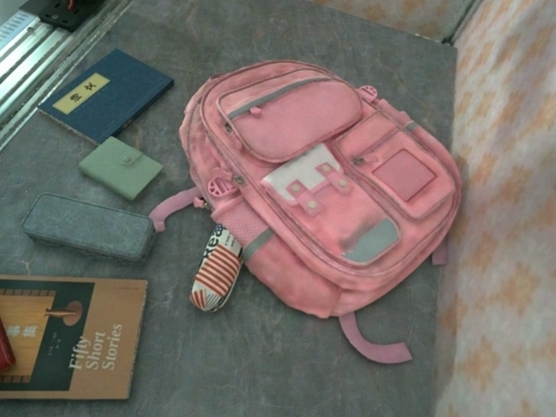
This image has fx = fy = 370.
Query: 100 cm: is the pink backpack at (361, 205) farther than that from the camera?
(A) Yes (B) No
Result: (B)
Query: Estimate how far from the lens the dark blue book at (81, 107) is.
(A) 39.4 cm (B) 25.2 cm (C) 61.6 cm (D) 96.5 cm
Result: (C)
Query: What's the difference between how far the green wallet at (124, 172) is and how far the blue grey pencil case at (109, 239) is from the camera?
(A) 29.2 cm (B) 15.0 cm (C) 7.7 cm
Result: (C)
Query: I want to know how far the spot at (101, 80) is from the camera.
(A) 649.1 cm (B) 65.0 cm (C) 140.0 cm (D) 301.5 cm
Result: (B)
Query: Find the distance between the spot at (50, 332) and the dark blue book at (81, 107).
(A) 36.0 cm (B) 22.5 cm
Result: (A)
